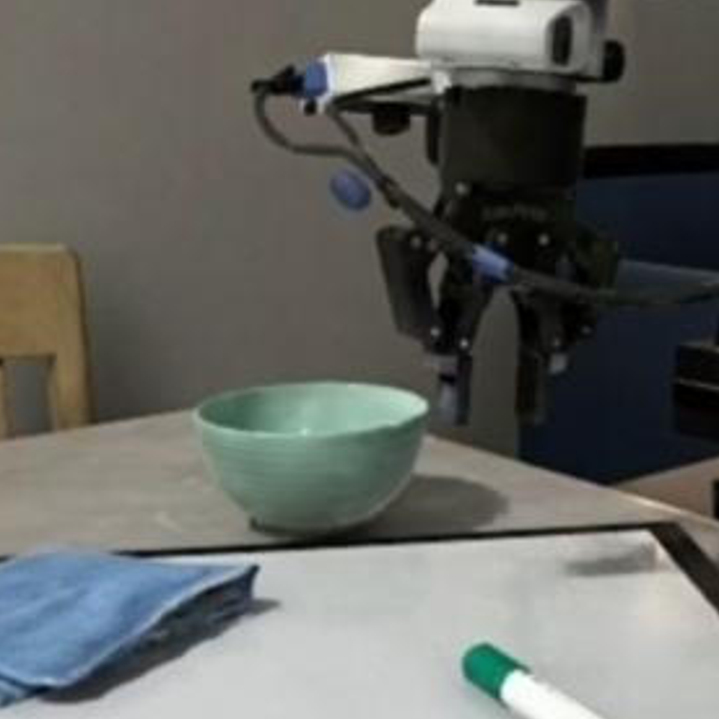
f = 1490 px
* **object width the green bowl:** 13cm
